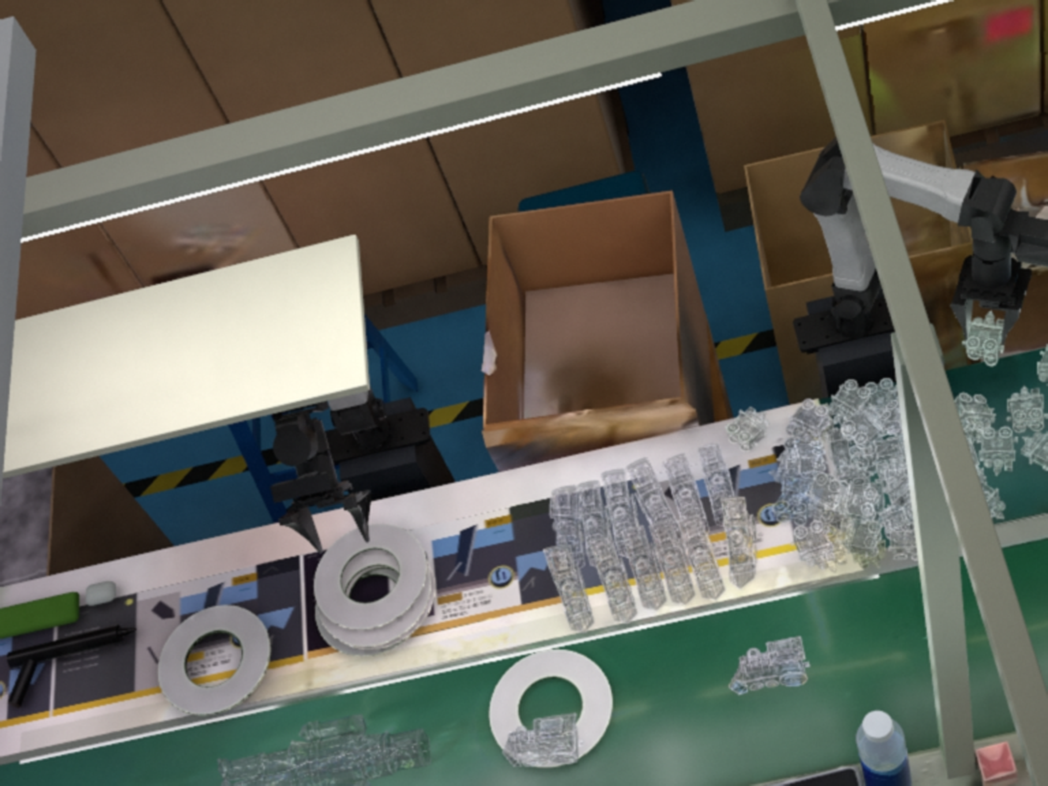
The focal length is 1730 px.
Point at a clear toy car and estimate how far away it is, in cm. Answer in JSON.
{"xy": [801, 459], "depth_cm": 274.1}
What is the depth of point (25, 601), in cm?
305.0
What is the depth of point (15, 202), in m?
1.348
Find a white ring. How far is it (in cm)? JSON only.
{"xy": [557, 665], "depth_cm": 272.1}
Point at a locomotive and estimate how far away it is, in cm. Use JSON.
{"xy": [617, 583], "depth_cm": 270.9}
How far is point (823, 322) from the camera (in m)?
2.962
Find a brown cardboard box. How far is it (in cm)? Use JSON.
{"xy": [586, 292], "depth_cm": 330.5}
